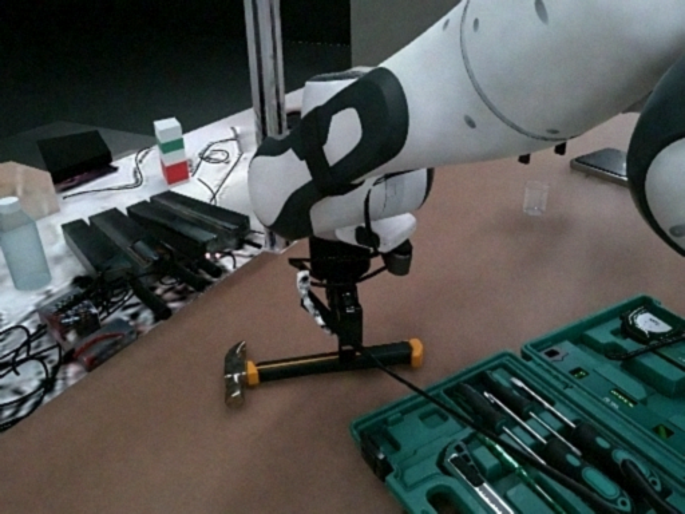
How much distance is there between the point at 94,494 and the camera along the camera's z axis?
26.08 inches

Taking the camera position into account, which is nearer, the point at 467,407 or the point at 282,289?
the point at 467,407

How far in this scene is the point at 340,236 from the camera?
68.4 cm

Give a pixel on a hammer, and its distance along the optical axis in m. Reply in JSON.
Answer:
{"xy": [265, 372], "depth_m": 0.804}

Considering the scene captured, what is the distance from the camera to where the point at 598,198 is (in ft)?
4.268

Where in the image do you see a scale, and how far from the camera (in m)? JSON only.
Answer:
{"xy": [602, 161], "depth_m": 1.420}

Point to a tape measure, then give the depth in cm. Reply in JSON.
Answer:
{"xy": [648, 331], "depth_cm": 81.8}

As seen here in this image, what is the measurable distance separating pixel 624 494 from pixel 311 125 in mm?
454

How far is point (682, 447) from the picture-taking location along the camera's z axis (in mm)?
649

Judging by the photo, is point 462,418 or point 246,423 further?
point 246,423

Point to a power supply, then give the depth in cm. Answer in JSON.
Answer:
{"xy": [94, 248], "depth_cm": 109.3}

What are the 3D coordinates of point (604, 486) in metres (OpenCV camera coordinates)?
(0.253, 0.222, 0.591)

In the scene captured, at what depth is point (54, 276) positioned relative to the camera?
3.578 ft

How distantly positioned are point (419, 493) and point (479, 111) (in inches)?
15.84

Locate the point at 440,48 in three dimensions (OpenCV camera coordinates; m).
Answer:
(0.059, -0.126, 0.370)

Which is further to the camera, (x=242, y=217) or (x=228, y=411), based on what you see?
(x=242, y=217)

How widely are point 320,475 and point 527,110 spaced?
48.4cm

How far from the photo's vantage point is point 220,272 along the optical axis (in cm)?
105.5

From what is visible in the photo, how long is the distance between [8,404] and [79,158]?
1357 mm

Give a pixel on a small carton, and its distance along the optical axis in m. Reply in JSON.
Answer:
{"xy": [165, 139], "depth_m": 1.383}

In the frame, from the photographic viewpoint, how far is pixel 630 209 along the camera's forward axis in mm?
1250

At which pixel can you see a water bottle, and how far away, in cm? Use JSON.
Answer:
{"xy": [24, 260], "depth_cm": 102.3}

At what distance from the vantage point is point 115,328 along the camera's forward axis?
0.900m
